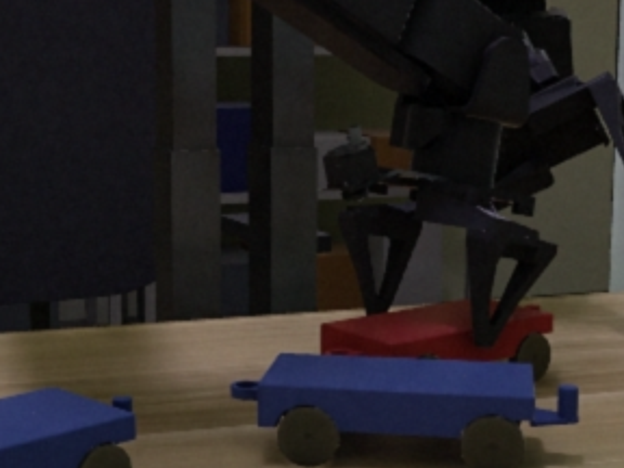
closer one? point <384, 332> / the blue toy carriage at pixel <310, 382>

The blue toy carriage at pixel <310, 382>.

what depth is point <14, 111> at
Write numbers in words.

One thousand nine hundred eighty-eight millimetres.

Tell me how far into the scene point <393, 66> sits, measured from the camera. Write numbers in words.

Eight hundred one millimetres.

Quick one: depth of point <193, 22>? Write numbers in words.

One thousand one hundred forty-four millimetres.

